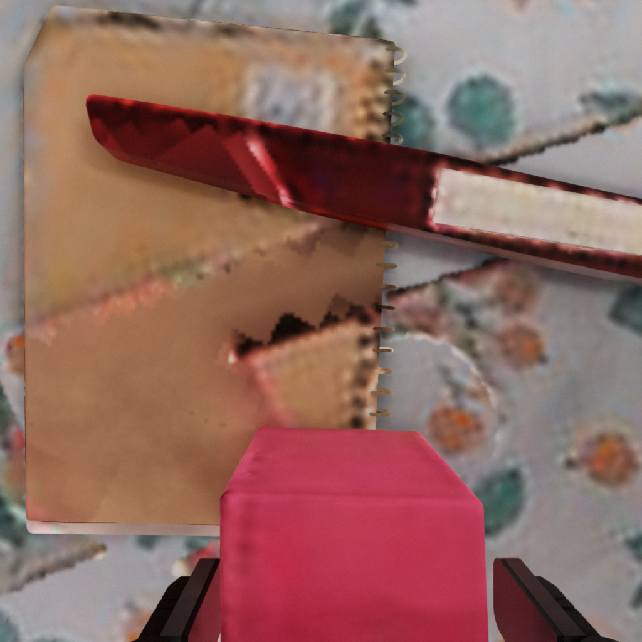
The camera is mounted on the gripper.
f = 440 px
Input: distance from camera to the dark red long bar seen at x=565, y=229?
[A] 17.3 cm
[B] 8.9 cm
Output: [A]
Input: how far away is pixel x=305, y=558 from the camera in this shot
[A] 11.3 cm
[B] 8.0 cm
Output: [A]
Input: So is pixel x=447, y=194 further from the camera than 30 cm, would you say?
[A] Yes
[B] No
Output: [B]
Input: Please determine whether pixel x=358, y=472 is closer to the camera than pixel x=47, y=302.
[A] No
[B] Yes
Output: [B]
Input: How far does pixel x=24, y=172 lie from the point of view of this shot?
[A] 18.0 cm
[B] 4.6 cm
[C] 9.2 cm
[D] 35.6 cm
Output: [A]
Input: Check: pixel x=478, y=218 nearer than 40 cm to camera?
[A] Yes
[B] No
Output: [A]
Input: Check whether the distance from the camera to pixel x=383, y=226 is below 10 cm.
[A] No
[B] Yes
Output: [A]
